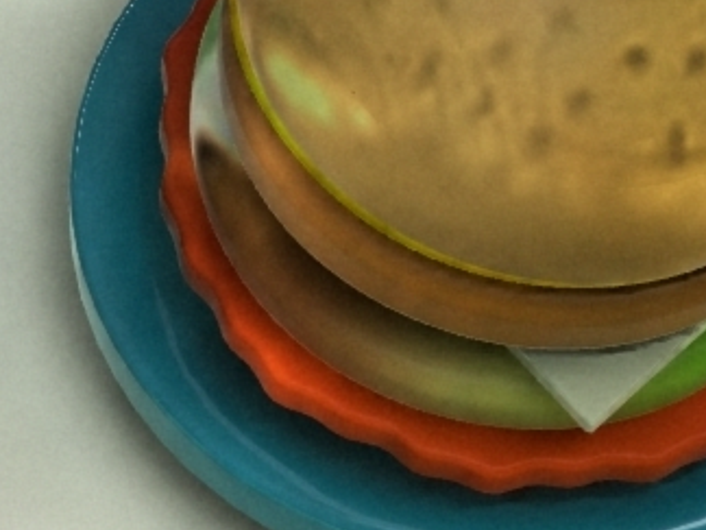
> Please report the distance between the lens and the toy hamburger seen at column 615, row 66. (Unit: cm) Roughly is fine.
53 cm
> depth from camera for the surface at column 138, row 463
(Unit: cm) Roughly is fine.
58 cm
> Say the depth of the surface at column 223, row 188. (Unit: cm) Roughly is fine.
56 cm
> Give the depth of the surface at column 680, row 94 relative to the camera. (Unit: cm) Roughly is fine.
53 cm
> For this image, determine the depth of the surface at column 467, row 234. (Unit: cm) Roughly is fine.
53 cm
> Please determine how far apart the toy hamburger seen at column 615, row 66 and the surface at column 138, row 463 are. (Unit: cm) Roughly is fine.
8 cm
